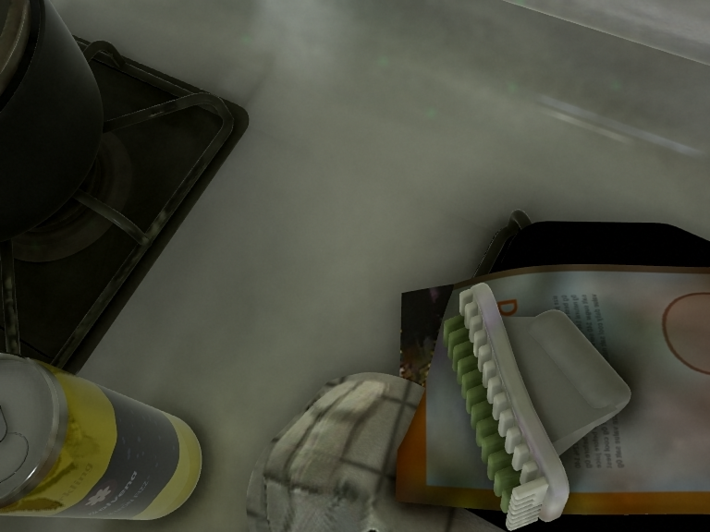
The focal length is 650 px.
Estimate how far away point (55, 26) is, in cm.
34.1
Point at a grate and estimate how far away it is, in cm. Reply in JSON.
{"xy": [227, 121], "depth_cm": 43.5}
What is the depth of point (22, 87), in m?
0.31
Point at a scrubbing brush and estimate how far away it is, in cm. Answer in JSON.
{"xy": [531, 416], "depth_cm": 25.7}
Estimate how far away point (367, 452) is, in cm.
29.4
